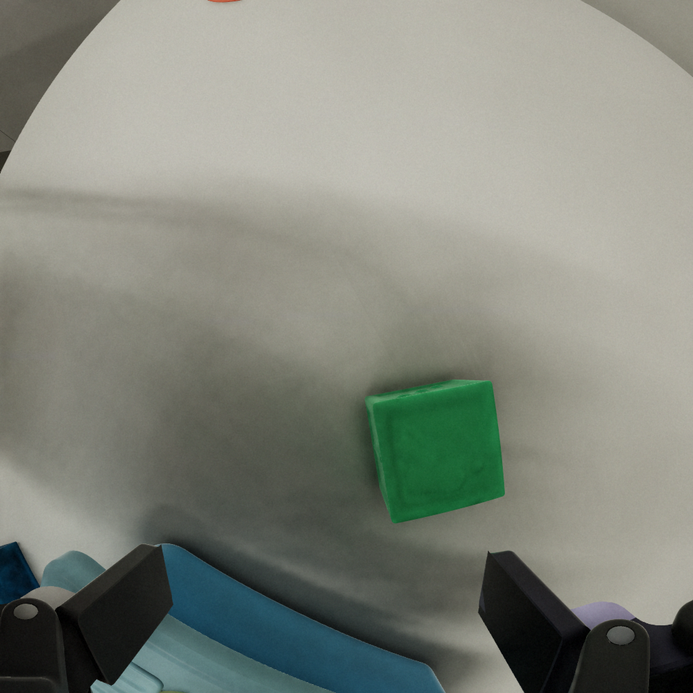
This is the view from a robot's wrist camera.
Prompt: Camera distance of the green block at (426, 439)?
Response: 0.142 m

Prompt: How far is pixel (73, 76) from me, looking through this camera?
Response: 0.213 m

Prompt: Calculate the distance from pixel (470, 503) to the green block at (426, 439).
Response: 0.037 m

Prompt: Which one is more distant from the lens: pixel (470, 503) or pixel (666, 233)?
Response: Pixel (666, 233)

